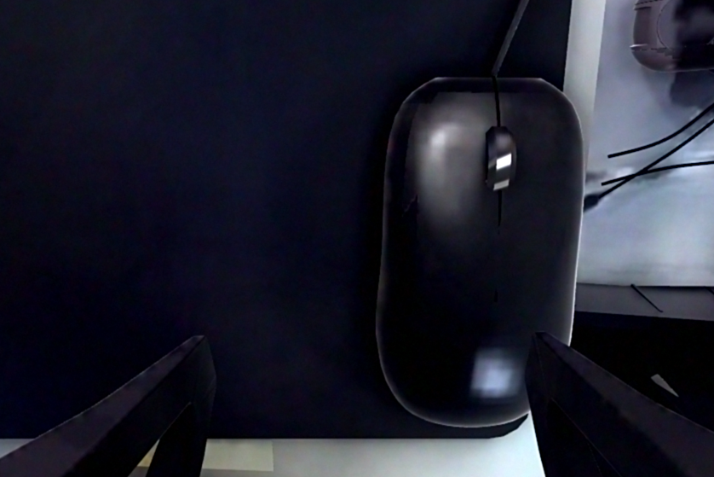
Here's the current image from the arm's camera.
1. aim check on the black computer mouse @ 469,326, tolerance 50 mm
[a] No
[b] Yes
b
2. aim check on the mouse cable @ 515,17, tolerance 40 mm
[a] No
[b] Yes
a
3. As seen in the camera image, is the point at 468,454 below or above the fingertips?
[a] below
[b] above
a
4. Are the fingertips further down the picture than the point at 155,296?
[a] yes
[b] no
a
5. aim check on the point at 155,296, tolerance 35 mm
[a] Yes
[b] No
b
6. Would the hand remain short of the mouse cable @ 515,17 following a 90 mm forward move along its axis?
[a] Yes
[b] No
b
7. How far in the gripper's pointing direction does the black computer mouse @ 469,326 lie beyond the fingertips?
20 mm
